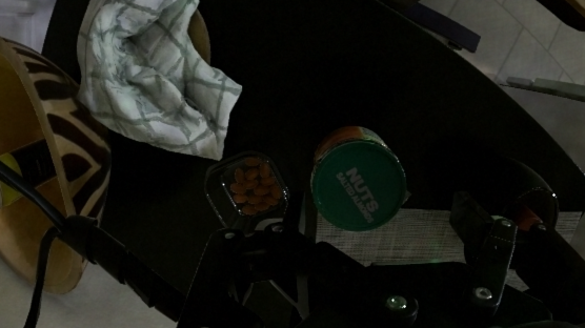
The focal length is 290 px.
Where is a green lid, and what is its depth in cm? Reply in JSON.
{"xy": [348, 196], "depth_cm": 26.0}
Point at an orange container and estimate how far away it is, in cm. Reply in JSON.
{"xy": [342, 138], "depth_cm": 26.4}
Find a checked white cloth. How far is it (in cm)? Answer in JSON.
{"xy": [147, 103], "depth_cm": 23.8}
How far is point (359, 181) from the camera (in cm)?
25.6
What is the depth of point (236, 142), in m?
0.316
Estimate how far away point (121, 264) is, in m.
0.076
